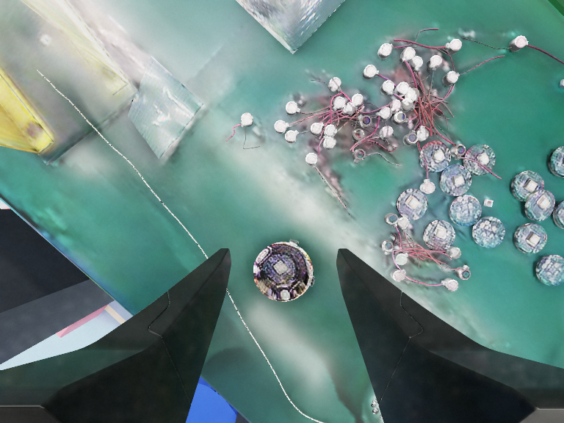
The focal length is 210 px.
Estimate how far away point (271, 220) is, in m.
0.14
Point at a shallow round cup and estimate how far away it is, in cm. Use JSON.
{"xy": [281, 293], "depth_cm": 13.8}
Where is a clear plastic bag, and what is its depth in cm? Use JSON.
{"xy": [172, 113], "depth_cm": 13.5}
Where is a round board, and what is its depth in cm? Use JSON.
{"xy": [461, 205], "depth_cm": 13.8}
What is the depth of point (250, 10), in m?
0.14
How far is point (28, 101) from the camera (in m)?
0.14
